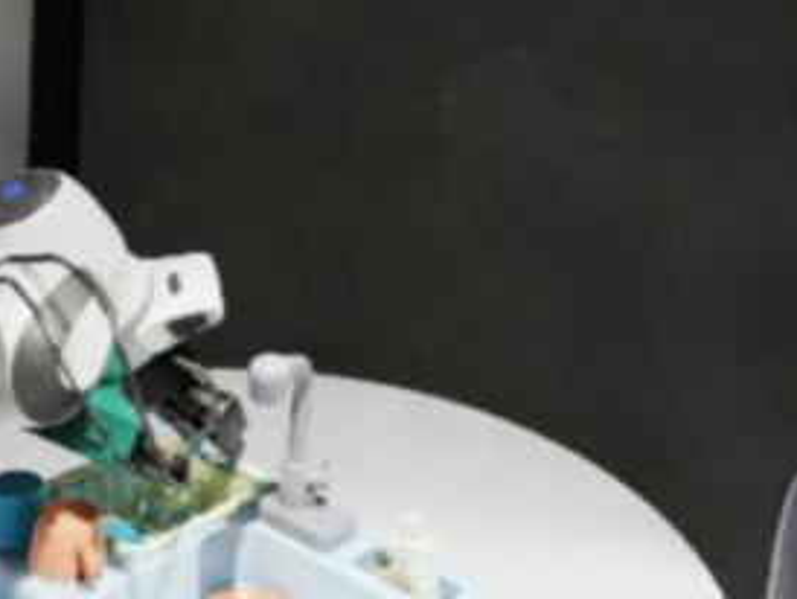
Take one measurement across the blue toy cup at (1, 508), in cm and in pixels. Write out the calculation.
Actual span ≈ 6.0 cm
Edge pixels: (1, 471), (1, 545)
Span in pixels = 545 - 471 = 74 px
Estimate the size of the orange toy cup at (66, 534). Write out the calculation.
Actual span ≈ 6.2 cm
Edge pixels: (66, 500), (66, 580)
Span in pixels = 580 - 500 = 80 px
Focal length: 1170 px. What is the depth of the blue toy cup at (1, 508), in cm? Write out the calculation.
Depth = focal length · actual span / span in pixels = 1170 · 6.0 / 74 = 94.9 cm
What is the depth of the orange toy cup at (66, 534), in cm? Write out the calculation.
Depth = focal length · actual span / span in pixels = 1170 · 6.2 / 80 = 90.7 cm
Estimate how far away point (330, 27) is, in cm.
183.7
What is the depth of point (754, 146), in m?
1.62
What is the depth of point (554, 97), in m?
1.72
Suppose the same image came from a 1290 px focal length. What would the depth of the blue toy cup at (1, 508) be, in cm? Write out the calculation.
Depth = focal length · actual span / span in pixels = 1290 · 6.0 / 74 = 104.6 cm
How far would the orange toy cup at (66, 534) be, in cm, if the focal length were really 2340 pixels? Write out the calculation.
Depth = focal length · actual span / span in pixels = 2340 · 6.2 / 80 = 181.3 cm
